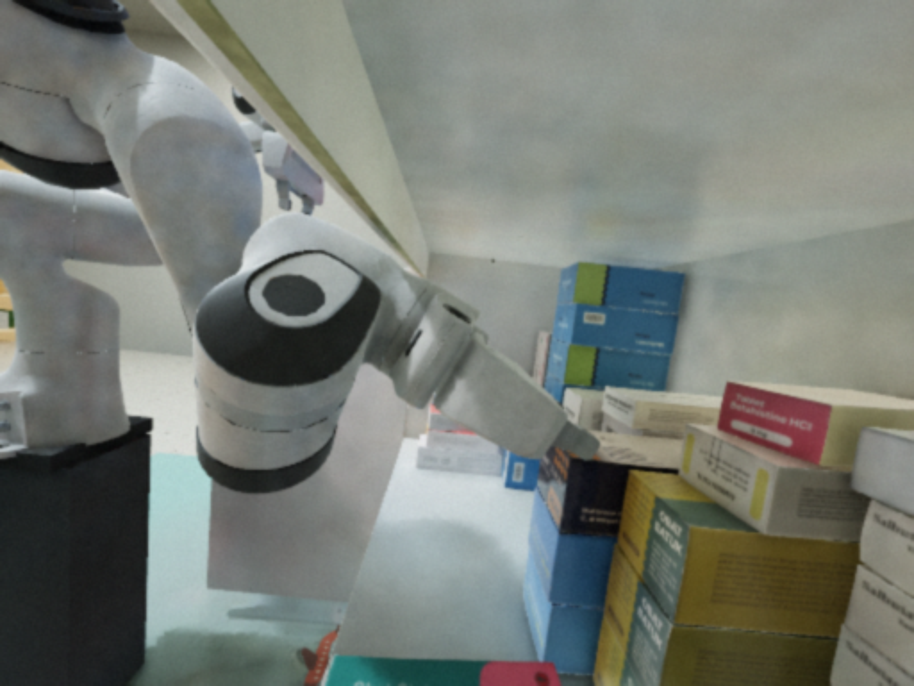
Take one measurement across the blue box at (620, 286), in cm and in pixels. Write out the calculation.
Actual size ≈ 6.3 cm
Edges: (618, 308), (623, 266)
Apparent size = √((623 − 618)² + (308 − 266)²) = 42 px
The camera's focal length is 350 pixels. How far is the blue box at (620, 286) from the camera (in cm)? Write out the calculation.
Depth = focal length × actual size / apparent size = 350 × 6.3 / 42 = 52.5 cm
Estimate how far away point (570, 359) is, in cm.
54.7
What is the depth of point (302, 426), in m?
0.217
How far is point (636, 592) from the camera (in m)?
0.238
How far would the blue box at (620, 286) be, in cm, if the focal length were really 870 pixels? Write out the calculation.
Depth = focal length × actual size / apparent size = 870 × 6.3 / 42 = 130.5 cm
